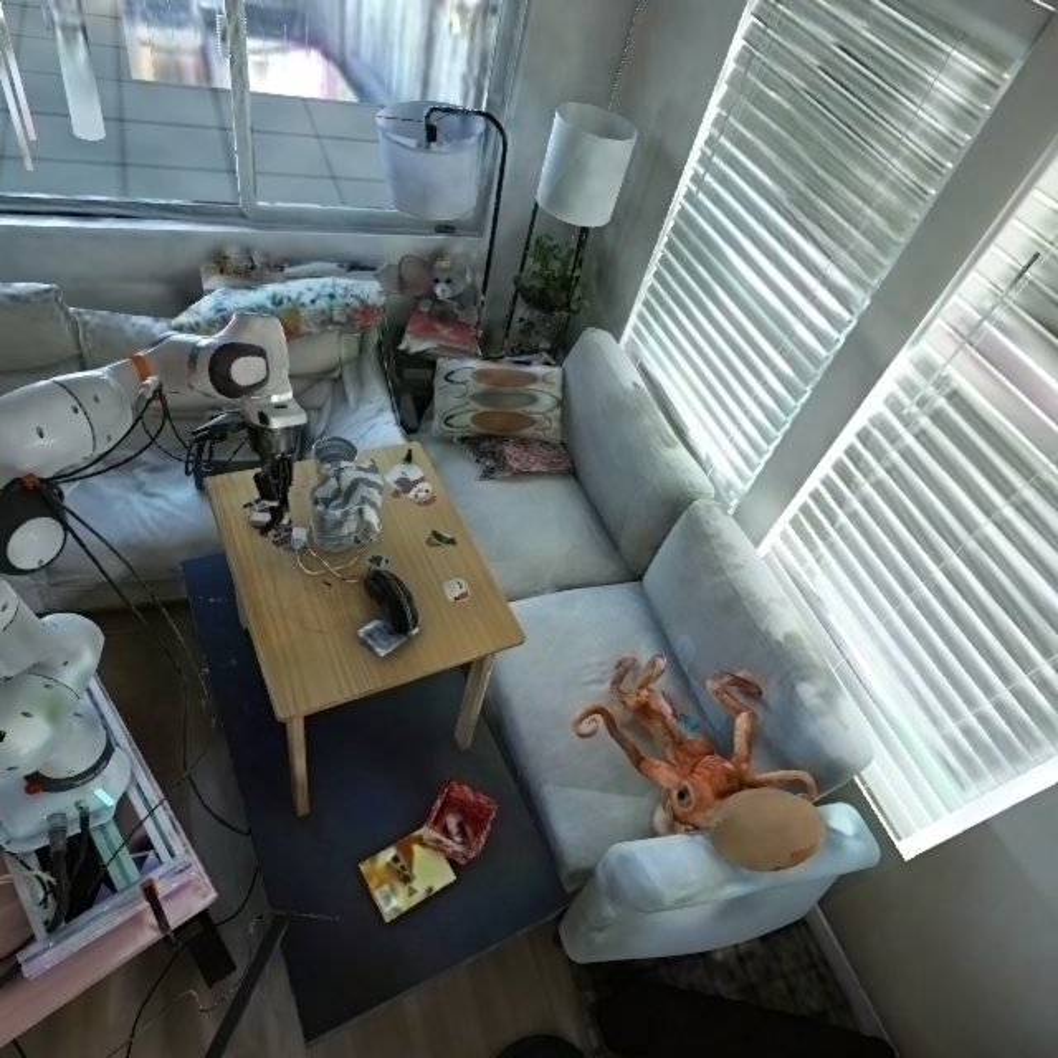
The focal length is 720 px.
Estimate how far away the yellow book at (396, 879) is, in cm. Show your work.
Actual span ≈ 17.6 cm
Edge pixels: (372, 894), (442, 853)
Span in pixels = √((442 − 372)² + (894 − 853)²) = 81 px
Depth = focal length × actual span / span in pixels = 720 × 17.6 / 81 = 156.4 cm
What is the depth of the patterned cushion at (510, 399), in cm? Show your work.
Actual span ≈ 45.6 cm
Edge pixels: (433, 398), (560, 401)
Span in pixels = √((560 − 433)² + (401 − 398)²) = 127 px
Depth = focal length × actual span / span in pixels = 720 × 45.6 / 127 = 258.5 cm
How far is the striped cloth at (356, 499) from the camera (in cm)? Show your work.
Actual span ≈ 13.1 cm
Edge pixels: (316, 497), (381, 501)
Span in pixels = √((381 − 316)² + (501 − 497)²) = 65 px
Depth = focal length × actual span / span in pixels = 720 × 13.1 / 65 = 145.1 cm
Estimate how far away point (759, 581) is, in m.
1.937
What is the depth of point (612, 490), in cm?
240.1
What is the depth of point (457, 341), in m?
2.748
